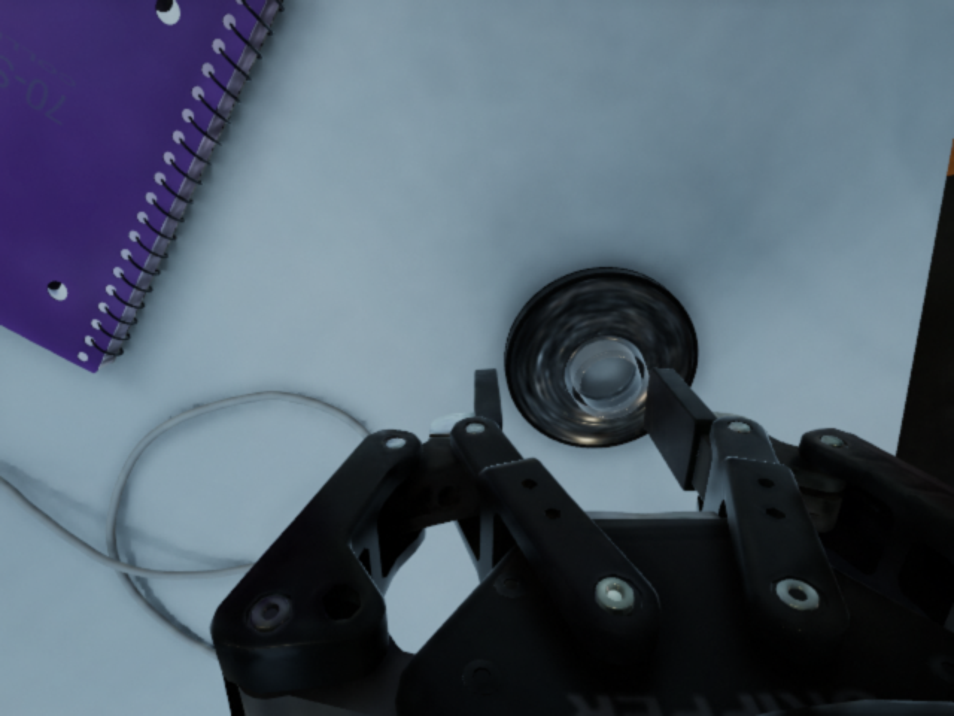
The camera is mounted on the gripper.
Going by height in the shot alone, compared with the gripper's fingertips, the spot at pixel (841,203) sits higher.
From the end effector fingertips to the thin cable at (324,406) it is 10.7 centimeters.
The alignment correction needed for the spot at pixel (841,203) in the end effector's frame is 10.3 centimeters right and 5.6 centimeters up.
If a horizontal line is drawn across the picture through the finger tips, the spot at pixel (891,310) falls above it.
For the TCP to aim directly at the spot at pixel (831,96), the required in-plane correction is 9.0 centimeters right and 9.1 centimeters up.
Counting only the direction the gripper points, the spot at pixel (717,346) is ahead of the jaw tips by 4.0 centimeters.
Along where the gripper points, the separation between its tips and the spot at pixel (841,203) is 3.9 centimeters.
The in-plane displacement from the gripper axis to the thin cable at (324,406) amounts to 9.5 centimeters left and 2.7 centimeters down.
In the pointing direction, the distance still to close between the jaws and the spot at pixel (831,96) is 3.9 centimeters.
